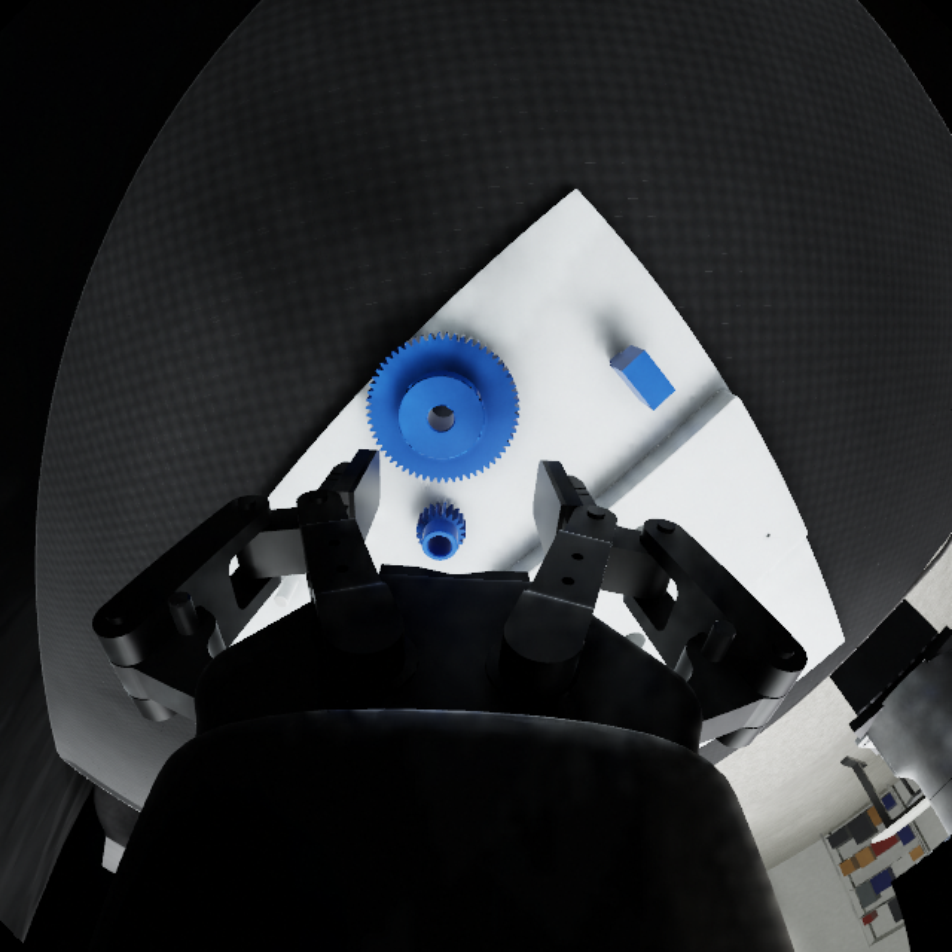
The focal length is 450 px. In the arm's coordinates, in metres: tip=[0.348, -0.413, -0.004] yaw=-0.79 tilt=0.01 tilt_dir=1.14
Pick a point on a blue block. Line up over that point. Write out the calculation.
Blue block: pixel (632, 369)
Going straight down, the gripper lands at: (459, 451)
Offset right in the image ≈ 0.062 m
Offset up in the image ≈ 0.044 m
Image right, in the arm's axes = (cos(yaw), sin(yaw)) = (cos(-0.79), sin(-0.79)) = (0.704, -0.710)
Image up, in the arm's axes = (-sin(yaw), cos(yaw)) = (0.710, 0.704)
Move = offset right * image right + offset up * image up = 0.062 * (0.704, -0.710) + 0.044 * (0.710, 0.704) = (0.075, -0.013) m
Goal = tip + move = (0.348, -0.413) + (0.075, -0.013) = (0.423, -0.426) m
Length of the move = sqrt(0.075^2 + (-0.013)^2) = 0.076 m
Lined up to begin with (within 0.02 m)? 0.076 >= 0.02, so no
